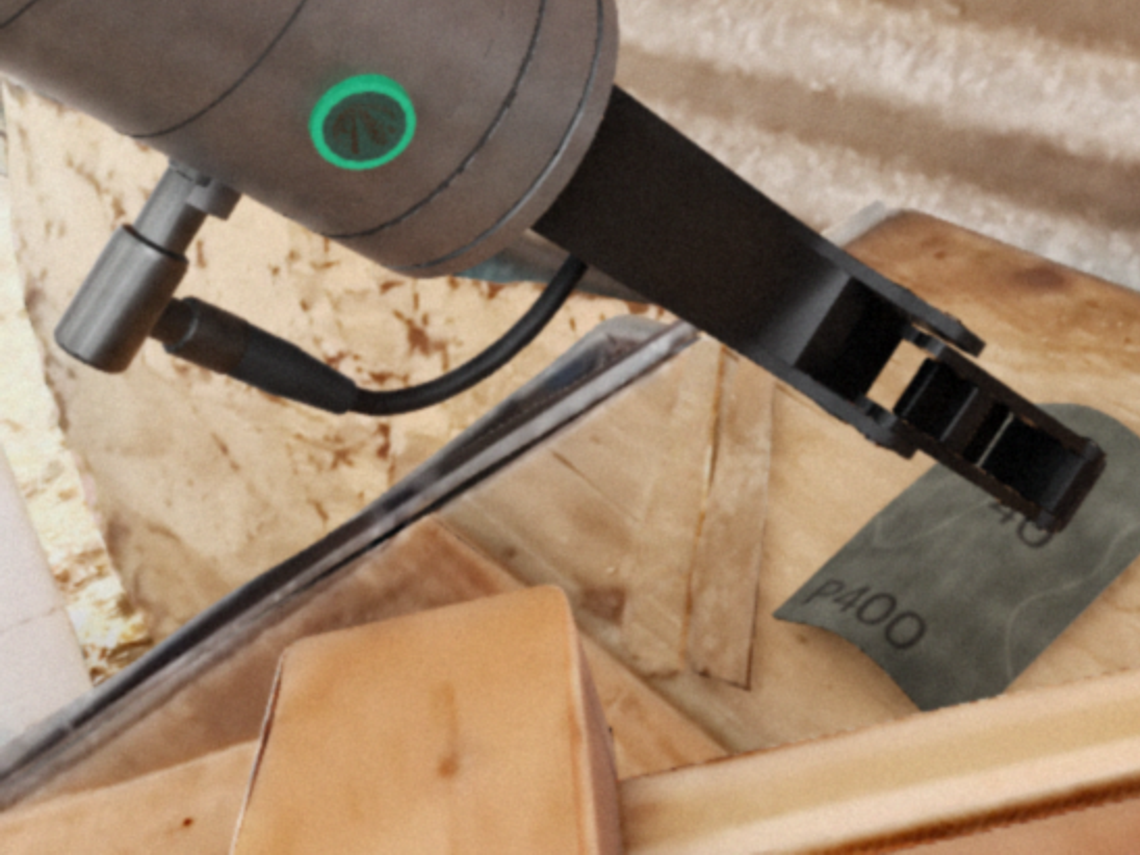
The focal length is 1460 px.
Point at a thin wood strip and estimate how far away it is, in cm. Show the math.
Location: (743, 450)
Endpoints: (703, 520), (765, 525)
Size in pixels = sqrt((765 - 703)^2 + (525 - 520)^2) = 62 px
Physical size: about 1.8 cm
Depth = focal length * physical size / size in pixels = 1460 * 1.8 / 62 = 42.4 cm
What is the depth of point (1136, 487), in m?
0.414
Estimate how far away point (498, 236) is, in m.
0.209
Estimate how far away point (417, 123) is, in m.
0.190
